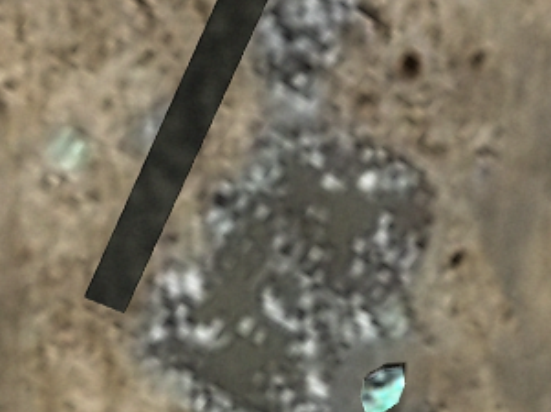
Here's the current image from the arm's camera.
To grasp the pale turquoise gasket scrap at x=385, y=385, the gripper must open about 0.011 m.
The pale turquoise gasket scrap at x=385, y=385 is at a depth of 0.239 m.
